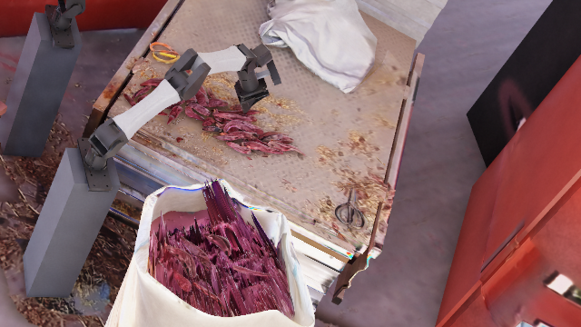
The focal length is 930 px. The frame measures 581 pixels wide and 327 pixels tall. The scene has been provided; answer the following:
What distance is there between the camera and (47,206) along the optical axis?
289.5 cm

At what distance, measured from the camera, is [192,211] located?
282.0cm

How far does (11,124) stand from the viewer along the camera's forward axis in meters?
3.31

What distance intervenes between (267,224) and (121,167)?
57.0cm

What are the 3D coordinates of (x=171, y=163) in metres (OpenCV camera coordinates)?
(-0.377, 0.001, 2.949)

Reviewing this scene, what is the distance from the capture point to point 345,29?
148.89 inches

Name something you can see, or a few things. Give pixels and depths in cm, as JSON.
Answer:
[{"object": "long chili", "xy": [253, 119], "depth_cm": 319.5}, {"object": "scissors", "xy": [360, 214], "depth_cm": 312.1}, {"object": "white sack", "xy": [340, 34], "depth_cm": 374.5}, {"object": "red chili", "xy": [180, 277], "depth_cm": 259.6}]

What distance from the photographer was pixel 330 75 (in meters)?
3.60

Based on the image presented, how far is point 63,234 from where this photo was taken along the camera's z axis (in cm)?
284.9

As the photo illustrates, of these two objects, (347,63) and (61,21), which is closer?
(61,21)

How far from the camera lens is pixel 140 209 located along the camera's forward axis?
10.127 feet

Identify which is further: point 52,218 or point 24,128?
point 24,128

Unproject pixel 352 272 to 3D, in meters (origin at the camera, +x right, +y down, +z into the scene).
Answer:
(0.211, 0.372, 3.173)

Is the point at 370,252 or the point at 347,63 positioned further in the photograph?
the point at 347,63

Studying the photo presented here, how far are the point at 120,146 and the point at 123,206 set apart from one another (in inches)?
17.16

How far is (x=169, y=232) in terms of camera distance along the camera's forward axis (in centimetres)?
270.8

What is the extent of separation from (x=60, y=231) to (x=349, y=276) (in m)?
1.00

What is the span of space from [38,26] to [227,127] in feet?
2.32
